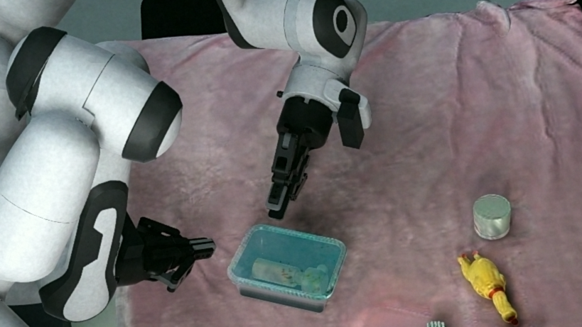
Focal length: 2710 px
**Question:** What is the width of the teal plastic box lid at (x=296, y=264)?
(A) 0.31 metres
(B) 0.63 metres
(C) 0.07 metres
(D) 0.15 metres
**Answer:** D

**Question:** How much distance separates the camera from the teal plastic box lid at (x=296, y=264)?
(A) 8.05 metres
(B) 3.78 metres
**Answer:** B

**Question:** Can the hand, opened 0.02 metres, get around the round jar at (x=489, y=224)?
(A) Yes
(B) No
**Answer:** B

